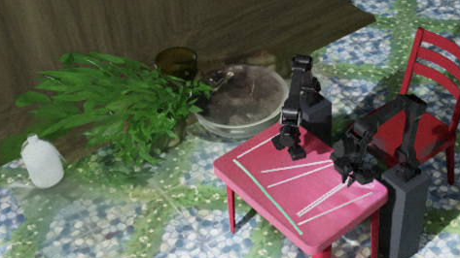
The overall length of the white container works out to 0.3m.
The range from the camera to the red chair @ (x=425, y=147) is 3.1m.
